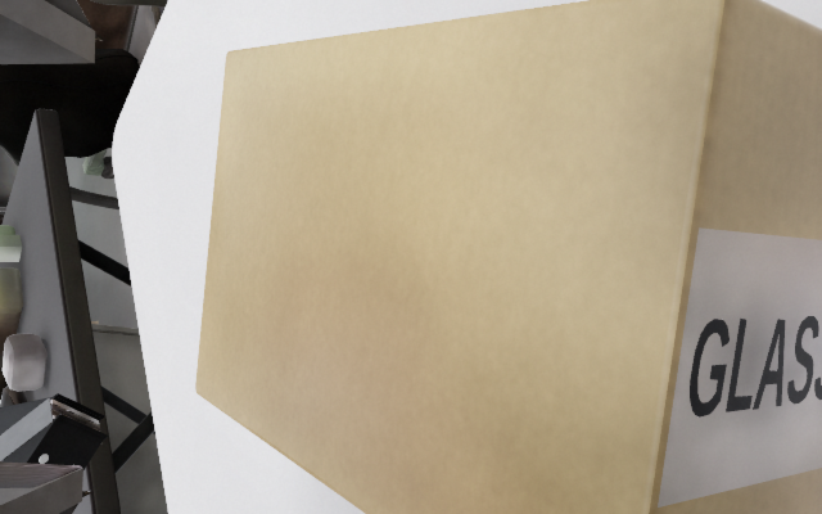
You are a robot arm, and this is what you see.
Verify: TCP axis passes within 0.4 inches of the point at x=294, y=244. No.
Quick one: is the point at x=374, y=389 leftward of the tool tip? No.
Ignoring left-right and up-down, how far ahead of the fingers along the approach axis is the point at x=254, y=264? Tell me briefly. 5.3 inches forward.
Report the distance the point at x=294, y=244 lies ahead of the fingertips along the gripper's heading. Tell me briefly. About 4.5 inches, forward only.
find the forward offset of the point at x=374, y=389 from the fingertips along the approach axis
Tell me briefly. Roughly 3.1 inches.
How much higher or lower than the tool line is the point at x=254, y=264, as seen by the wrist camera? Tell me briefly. You need 0.1 inches up.
